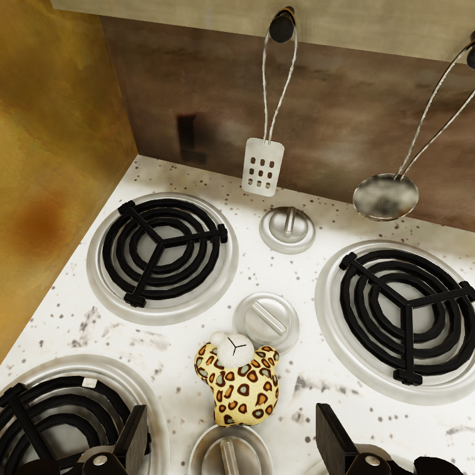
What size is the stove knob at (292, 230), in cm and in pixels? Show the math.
Actual size ≈ 5.2 cm
Edges: (258, 230), (315, 230)
Apparent size = 315 - 258 = 57 px
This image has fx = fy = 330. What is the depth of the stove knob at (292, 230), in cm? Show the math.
Distance = focal length · actual size / apparent size = 330 · 5.2 / 57 = 30.1 cm
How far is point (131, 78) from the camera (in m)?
0.284
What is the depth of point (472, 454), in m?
0.210
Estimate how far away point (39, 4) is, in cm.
19.7
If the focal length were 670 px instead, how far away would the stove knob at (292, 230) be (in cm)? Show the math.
Distance = focal length · actual size / apparent size = 670 · 5.2 / 57 = 61.1 cm
